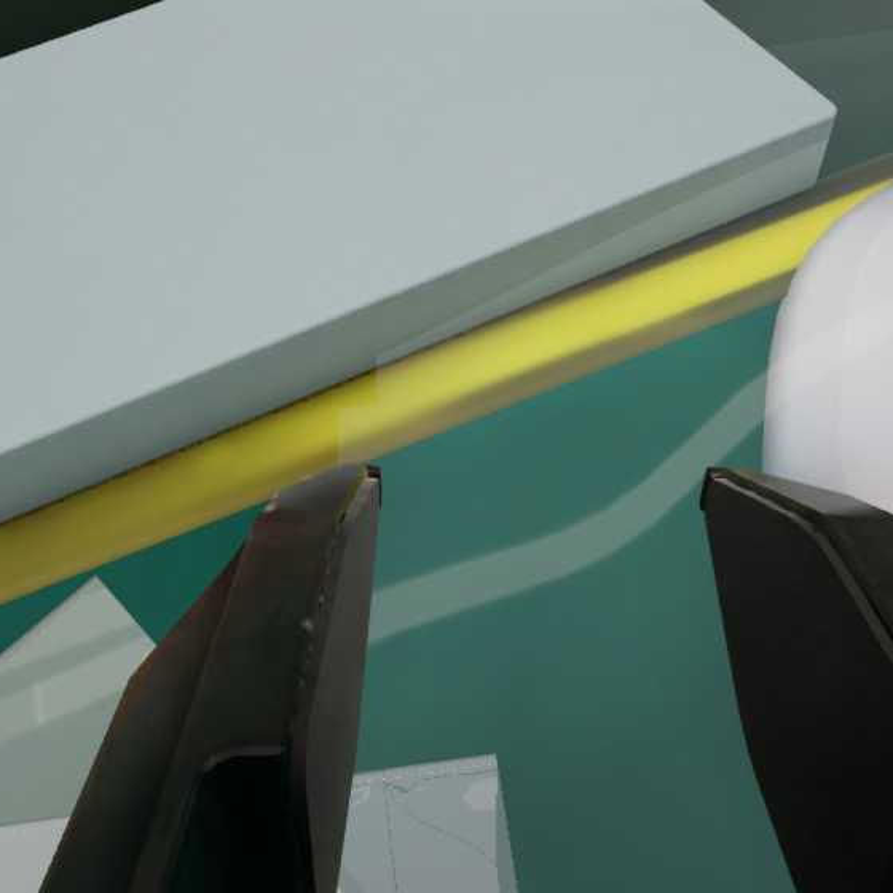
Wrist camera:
the white box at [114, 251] z-depth = 8 inches
sensor-to-surface at [123, 47] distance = 10 inches
the surface at [251, 112] z distance from camera = 9 inches
L/R offset from the jaws to the white box = 3 inches left
planar gripper move to the surface at [123, 47] = 4 inches left / 1 inch up
